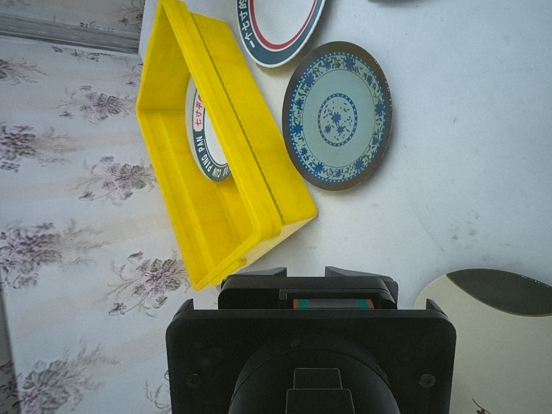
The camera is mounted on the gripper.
### fingertips to the yellow plastic bin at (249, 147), forward component along the tool axis only, in millimetres? Leave out the unit.
169

### What's the forward offset of pixel (182, 229) from the fingertips along the tool axis, in millimetres? Leave out the unit.
286

### How big a vertical shift, in the tool frame, aims the gripper at the yellow plastic bin, in millimetres?
up by 84

### How far is the green patterned plate at (330, 129) from the end of the gripper fingers, in millimetres? Leave out the unit.
185

### Pixel (351, 83) is how far from the camera, in millimetres? Leave out the unit.
308

### Which direction, left or right, aligns the end effector with the yellow plastic bin?
left

### sideways + vertical offset from gripper axis to pixel (351, 83)
[millimetres]
right by 49 and up by 150

